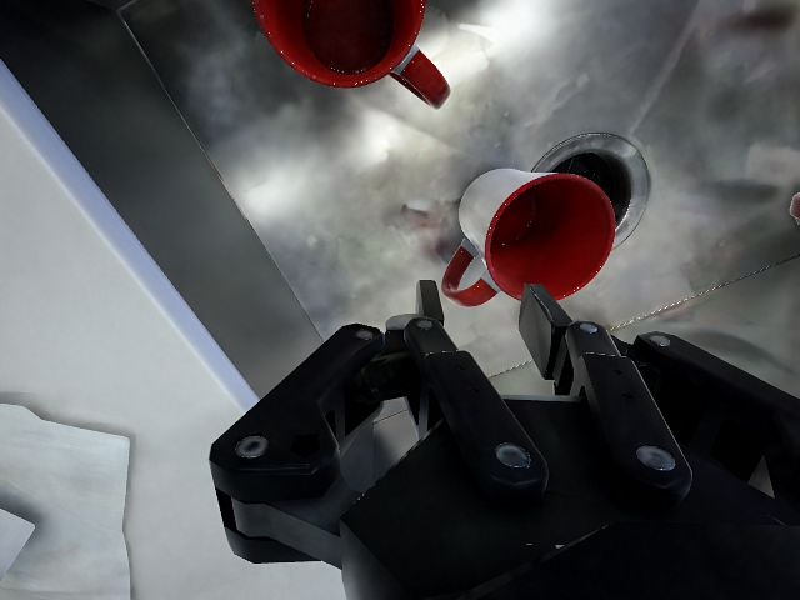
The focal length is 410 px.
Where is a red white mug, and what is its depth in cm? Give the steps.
Position in the image: (566, 251)
Edge pixels: (467, 238), (614, 238)
Apparent size = 614 - 467 = 147 px
True size: about 10.4 cm
Distance from the camera = focal length * true size / apparent size = 410 * 10.4 / 147 = 29.0 cm
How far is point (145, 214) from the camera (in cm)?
22.7
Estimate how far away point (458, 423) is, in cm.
8.0
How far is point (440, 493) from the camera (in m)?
0.071
